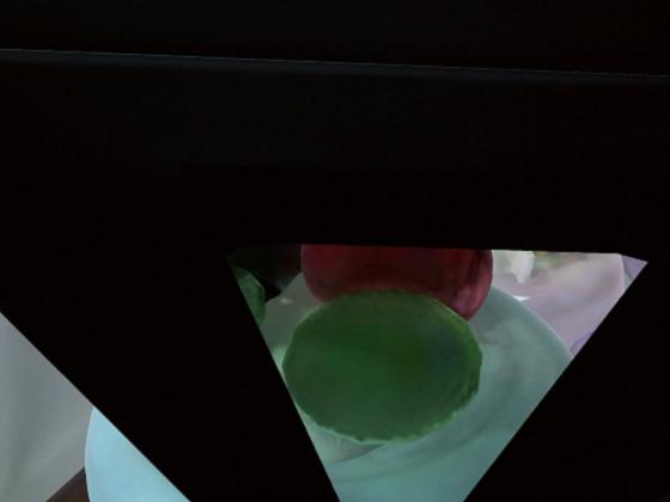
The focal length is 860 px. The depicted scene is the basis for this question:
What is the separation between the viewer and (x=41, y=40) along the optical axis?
0.038 metres

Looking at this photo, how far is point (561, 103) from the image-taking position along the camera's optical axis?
40 millimetres

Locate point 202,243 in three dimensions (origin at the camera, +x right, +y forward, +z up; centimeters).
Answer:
(-0.7, 4.5, 0.0)

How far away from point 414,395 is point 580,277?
0.184 m

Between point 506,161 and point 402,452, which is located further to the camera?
point 402,452

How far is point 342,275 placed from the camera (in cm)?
10.2

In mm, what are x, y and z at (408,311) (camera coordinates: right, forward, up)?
(8, 97, -7)

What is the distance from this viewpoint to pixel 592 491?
70 mm

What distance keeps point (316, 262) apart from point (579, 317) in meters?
0.172

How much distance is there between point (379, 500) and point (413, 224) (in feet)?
0.149

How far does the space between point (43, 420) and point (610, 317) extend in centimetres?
28.0

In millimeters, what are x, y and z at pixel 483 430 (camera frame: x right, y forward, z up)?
(17, 97, -20)

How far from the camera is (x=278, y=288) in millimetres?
113

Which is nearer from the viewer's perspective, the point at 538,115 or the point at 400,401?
the point at 538,115

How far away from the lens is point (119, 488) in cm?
9.8

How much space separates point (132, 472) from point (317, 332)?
27 mm

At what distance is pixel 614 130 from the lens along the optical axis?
0.133 ft

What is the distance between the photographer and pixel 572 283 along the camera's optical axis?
0.850ft

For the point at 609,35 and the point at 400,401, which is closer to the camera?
the point at 609,35

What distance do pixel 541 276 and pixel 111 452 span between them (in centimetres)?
18.4

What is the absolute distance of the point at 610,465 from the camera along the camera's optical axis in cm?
6.6
